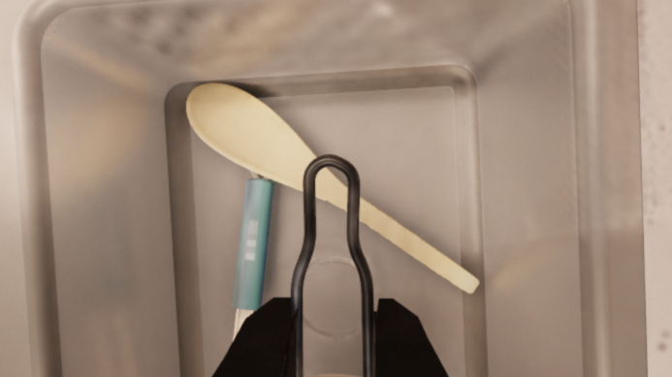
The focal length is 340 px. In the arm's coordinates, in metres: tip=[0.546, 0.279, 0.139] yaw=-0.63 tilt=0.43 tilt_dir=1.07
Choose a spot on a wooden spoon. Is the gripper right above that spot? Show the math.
Wooden spoon: pixel (253, 139)
Spot straight below the gripper: (345, 248)
Offset right in the image ~ -0.042 m
Offset up in the image ~ 0.053 m
Image right, in the arm's axes = (cos(yaw), sin(yaw)) = (cos(-0.63), sin(-0.63)) = (0.808, -0.589)
Image up, in the arm's axes = (-sin(yaw), cos(yaw)) = (0.589, 0.808)
Move = offset right * image right + offset up * image up = -0.042 * (0.808, -0.589) + 0.053 * (0.589, 0.808) = (-0.003, 0.068) m
Goal = tip + move = (0.546, 0.279) + (-0.003, 0.068) = (0.543, 0.347) m
Distance to move = sqrt((-0.003)**2 + 0.068**2) = 0.068 m
Lined up (within 0.02 m)? 0.068 >= 0.02, so no
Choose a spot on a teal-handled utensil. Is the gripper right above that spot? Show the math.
Teal-handled utensil: pixel (254, 247)
Spot straight below the gripper: (345, 248)
Offset right in the image ~ -0.041 m
Offset up in the image ~ 0.004 m
Image right, in the arm's axes = (cos(yaw), sin(yaw)) = (cos(-0.63), sin(-0.63)) = (0.808, -0.589)
Image up, in the arm's axes = (-sin(yaw), cos(yaw)) = (0.589, 0.808)
Move = offset right * image right + offset up * image up = -0.041 * (0.808, -0.589) + 0.004 * (0.589, 0.808) = (-0.031, 0.027) m
Goal = tip + move = (0.546, 0.279) + (-0.031, 0.027) = (0.515, 0.306) m
Distance to move = sqrt((-0.031)**2 + 0.027**2) = 0.041 m
Lined up (within 0.02 m)? 0.041 >= 0.02, so no
